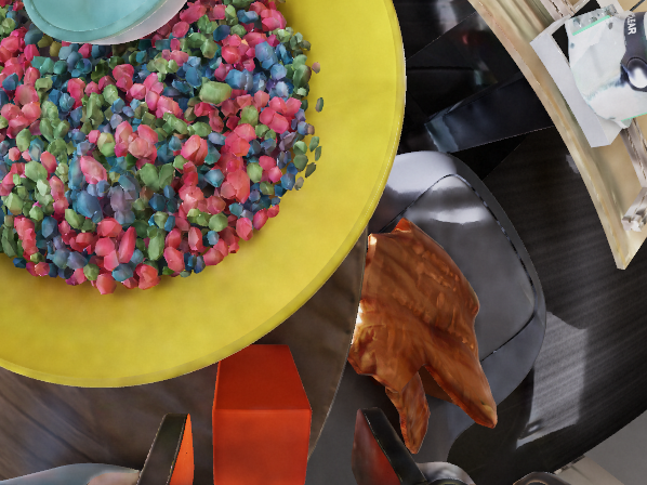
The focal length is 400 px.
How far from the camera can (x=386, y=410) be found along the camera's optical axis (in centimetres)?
77.9

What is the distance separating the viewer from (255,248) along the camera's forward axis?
12.0cm

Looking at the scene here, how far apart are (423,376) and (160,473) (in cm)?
93.5

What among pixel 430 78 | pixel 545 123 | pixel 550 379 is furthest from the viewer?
pixel 550 379

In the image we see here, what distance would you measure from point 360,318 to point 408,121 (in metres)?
0.831

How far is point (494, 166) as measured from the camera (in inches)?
43.72

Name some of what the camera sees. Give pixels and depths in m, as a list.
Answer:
- red block [262,384]: 0.122 m
- orange-brown cloth [420,310]: 0.733 m

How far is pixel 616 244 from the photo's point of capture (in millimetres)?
569

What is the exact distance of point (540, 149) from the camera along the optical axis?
54.03 inches

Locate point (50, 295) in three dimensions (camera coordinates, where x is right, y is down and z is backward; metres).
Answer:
(-0.090, 0.017, -0.109)

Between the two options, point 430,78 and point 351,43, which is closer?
point 351,43

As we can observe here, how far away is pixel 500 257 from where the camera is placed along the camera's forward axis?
940 mm

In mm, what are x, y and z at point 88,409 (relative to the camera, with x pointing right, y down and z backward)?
(-105, 78, -148)

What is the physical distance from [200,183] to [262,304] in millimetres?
48

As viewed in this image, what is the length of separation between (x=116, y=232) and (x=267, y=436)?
78 mm

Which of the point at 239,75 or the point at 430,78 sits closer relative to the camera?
the point at 239,75

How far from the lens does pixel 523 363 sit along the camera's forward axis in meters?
0.948

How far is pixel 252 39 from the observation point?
12.1cm
